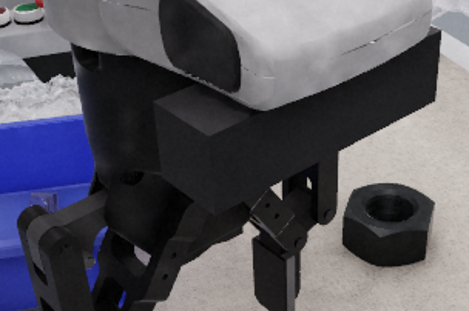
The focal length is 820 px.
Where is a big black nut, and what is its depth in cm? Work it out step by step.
Location: (404, 216)
Edges: (342, 225), (431, 225)
Span in the image = 431 - 342 = 89 px
Physical span ~ 5.6 cm
Distance from the camera = focal length * physical span / span in the image = 820 * 5.6 / 89 = 51.6 cm
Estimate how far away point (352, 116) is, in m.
0.239
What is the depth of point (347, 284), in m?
0.515
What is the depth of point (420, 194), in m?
0.543
